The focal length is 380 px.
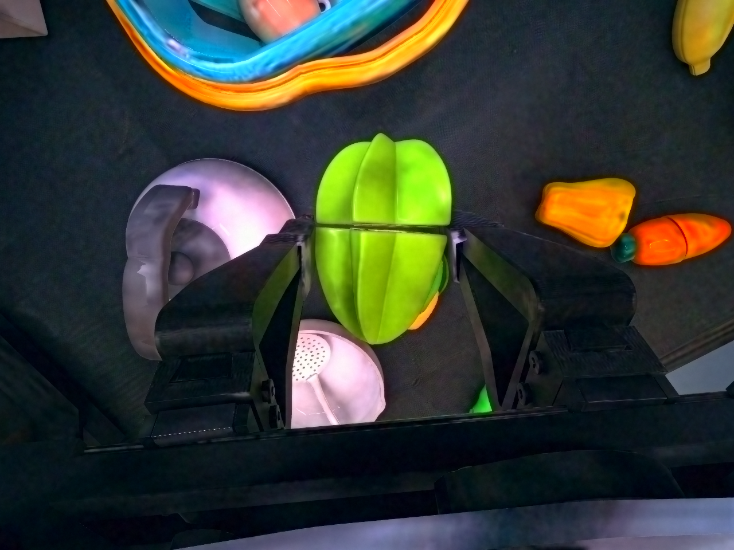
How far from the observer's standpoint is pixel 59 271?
0.325 metres

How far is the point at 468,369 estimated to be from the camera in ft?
1.149

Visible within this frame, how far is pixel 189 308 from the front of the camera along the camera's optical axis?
80mm

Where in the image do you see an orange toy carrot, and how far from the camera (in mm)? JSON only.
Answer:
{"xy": [656, 237], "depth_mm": 281}

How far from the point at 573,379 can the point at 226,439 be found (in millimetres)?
65

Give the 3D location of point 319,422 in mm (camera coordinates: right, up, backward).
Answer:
(-44, -137, -356)

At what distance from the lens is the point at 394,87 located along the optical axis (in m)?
0.280

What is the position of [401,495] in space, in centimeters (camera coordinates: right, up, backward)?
(0.7, -4.7, -8.1)

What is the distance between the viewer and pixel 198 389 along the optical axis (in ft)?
0.239

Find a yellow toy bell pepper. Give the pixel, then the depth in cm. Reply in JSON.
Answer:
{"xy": [610, 204], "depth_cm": 25.8}

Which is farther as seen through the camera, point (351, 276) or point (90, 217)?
point (90, 217)

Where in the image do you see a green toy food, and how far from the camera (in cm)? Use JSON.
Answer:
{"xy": [398, 269], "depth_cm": 13.6}

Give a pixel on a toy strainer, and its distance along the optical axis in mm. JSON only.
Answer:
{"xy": [329, 412], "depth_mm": 328}

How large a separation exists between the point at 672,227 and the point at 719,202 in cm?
6.4

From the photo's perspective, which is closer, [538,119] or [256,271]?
[256,271]

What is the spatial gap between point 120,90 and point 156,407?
0.986ft

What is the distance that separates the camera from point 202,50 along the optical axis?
0.169m

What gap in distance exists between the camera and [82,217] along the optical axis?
1.020 feet

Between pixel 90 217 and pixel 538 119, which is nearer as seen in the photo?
pixel 538 119

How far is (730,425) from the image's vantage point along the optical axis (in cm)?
6.5

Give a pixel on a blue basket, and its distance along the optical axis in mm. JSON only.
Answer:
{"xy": [288, 65], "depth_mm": 163}

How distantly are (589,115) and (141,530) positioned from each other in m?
0.341

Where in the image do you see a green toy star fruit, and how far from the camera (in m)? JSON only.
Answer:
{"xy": [361, 169], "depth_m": 0.120}
